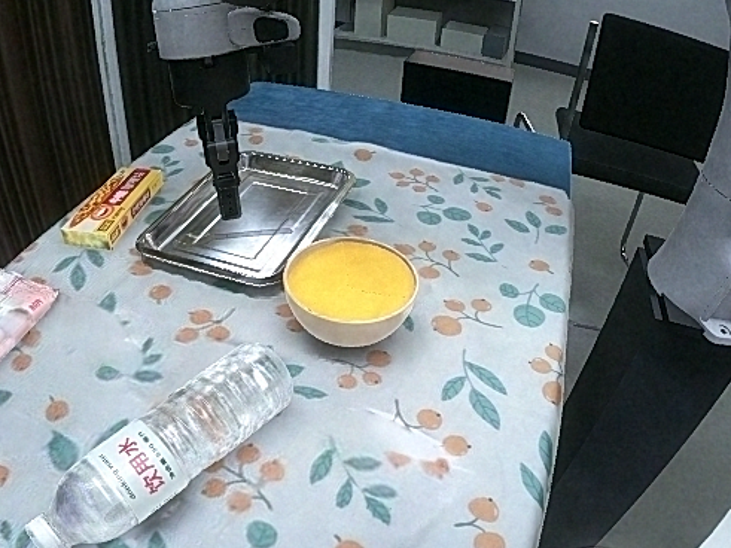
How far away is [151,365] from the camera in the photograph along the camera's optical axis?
0.46 m

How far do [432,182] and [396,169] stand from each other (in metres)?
0.06

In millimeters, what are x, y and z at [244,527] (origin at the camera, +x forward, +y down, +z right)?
(353, 173, -81)

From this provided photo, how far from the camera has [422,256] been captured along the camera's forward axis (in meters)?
0.61

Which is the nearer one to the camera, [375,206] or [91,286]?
[91,286]

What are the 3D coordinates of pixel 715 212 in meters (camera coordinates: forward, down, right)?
(0.510, -0.071, 0.363)

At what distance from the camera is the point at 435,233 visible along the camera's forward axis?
647 mm

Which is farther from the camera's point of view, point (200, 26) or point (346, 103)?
point (346, 103)

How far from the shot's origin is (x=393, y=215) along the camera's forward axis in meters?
0.67

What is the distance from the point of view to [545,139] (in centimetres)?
89.9

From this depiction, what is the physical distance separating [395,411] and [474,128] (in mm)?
594

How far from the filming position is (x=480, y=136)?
0.88 meters

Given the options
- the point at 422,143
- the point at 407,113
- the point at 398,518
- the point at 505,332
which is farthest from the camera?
the point at 407,113

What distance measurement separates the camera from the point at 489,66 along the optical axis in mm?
2190

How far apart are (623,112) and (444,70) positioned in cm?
100.2

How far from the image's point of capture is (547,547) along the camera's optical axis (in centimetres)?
89.9

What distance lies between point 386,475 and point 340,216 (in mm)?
343
